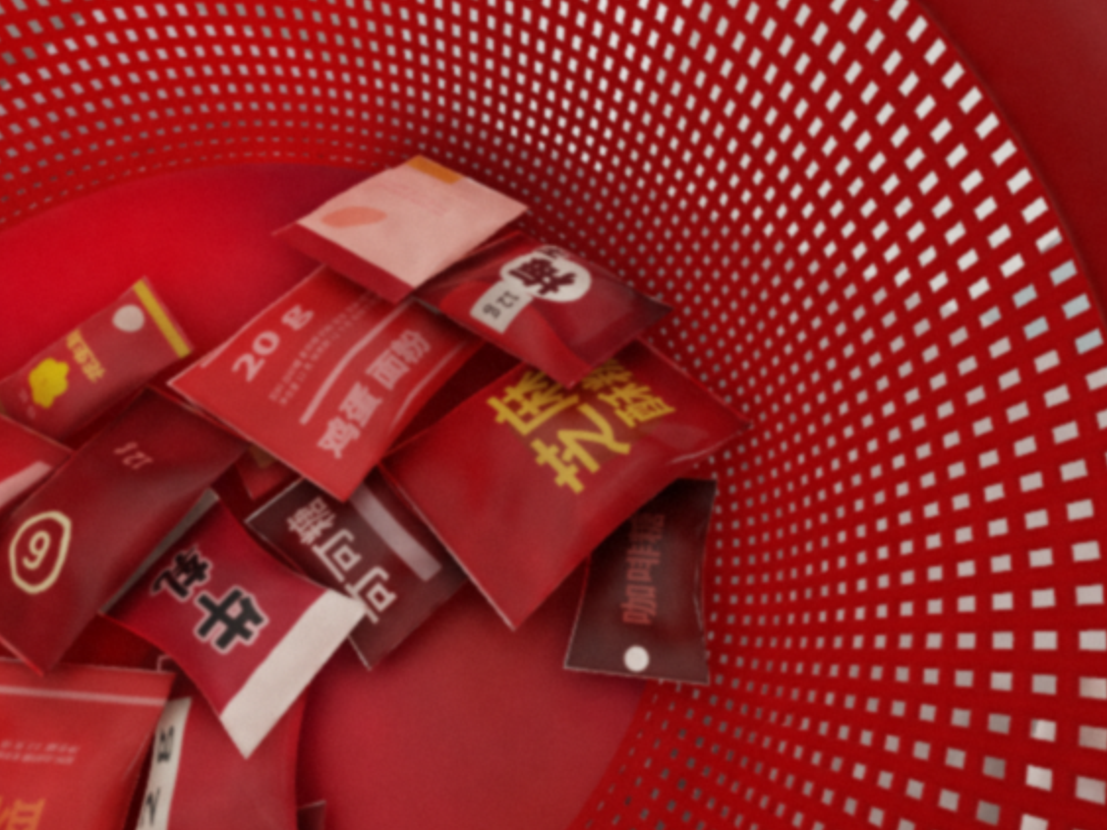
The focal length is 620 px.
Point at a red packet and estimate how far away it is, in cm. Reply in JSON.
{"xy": [343, 390], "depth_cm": 15.4}
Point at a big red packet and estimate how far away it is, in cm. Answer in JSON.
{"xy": [512, 474], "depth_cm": 14.8}
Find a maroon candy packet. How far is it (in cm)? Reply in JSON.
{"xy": [142, 449], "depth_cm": 15.1}
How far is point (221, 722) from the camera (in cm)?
13.3
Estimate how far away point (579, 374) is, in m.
0.151
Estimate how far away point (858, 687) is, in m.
0.109
